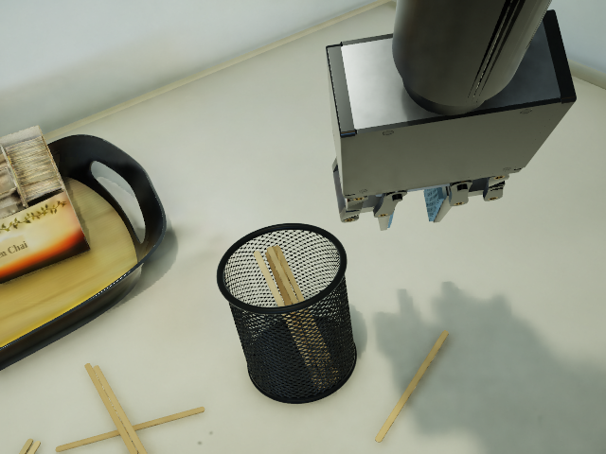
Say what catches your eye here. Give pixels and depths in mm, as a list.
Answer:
- tray (81,286): 651 mm
- beige wooden stirrer (434,352): 533 mm
- black mesh cup (273,344): 481 mm

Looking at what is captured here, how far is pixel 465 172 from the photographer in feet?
1.155

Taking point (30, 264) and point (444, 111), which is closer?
point (444, 111)

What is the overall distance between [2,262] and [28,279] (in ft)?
0.098

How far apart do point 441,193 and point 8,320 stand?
40.7 cm

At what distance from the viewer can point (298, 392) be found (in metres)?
0.523

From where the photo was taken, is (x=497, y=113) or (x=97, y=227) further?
(x=97, y=227)

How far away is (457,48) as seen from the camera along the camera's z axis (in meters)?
0.215

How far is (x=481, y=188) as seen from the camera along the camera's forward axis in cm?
41.9

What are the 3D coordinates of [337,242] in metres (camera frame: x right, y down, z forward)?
(0.024, 0.011, 0.496)

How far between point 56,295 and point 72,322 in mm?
54

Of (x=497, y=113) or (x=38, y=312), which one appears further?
(x=38, y=312)

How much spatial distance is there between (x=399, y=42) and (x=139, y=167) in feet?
1.715

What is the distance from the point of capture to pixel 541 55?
28.0 cm

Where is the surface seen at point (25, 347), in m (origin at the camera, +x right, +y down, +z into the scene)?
(-0.229, 0.099, 0.589)

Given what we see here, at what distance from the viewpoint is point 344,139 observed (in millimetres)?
282

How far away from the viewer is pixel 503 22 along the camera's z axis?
200 millimetres

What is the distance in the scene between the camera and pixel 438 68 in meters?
0.232
